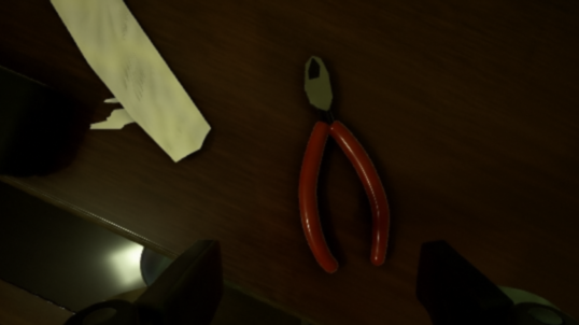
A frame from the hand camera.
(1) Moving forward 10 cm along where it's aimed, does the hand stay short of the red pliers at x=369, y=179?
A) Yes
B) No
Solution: B) No
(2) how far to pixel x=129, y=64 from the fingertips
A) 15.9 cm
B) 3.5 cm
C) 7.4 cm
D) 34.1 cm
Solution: A) 15.9 cm
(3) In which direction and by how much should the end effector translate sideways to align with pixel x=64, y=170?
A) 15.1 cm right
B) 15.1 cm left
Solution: B) 15.1 cm left
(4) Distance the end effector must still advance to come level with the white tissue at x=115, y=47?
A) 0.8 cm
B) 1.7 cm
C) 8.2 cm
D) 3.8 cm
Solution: C) 8.2 cm
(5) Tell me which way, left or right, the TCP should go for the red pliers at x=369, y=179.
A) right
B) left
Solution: A) right
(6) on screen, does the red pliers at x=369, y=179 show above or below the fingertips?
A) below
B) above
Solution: B) above
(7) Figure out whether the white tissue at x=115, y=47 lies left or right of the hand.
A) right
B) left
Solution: B) left
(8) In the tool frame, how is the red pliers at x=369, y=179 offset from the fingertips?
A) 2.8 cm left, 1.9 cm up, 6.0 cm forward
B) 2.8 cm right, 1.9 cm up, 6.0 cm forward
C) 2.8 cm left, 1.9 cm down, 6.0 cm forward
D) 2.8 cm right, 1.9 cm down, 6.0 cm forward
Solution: B) 2.8 cm right, 1.9 cm up, 6.0 cm forward
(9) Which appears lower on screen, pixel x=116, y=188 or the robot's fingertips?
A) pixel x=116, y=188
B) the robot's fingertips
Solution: B) the robot's fingertips
